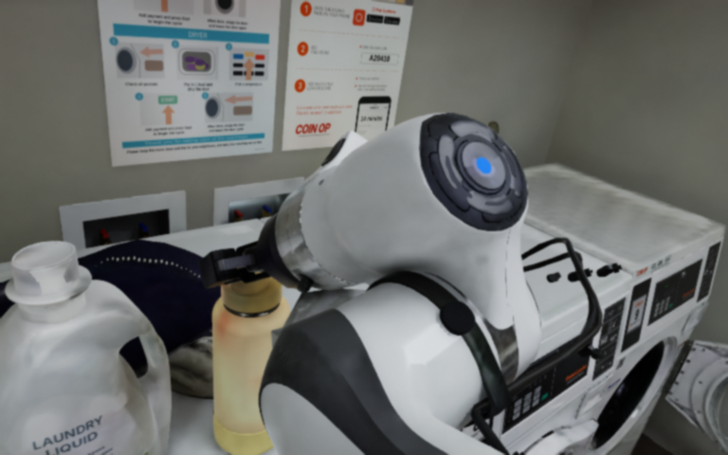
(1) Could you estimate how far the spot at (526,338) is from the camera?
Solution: Around 0.30 m
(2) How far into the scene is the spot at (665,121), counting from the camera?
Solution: Around 1.87 m
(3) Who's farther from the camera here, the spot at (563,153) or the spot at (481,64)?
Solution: The spot at (563,153)
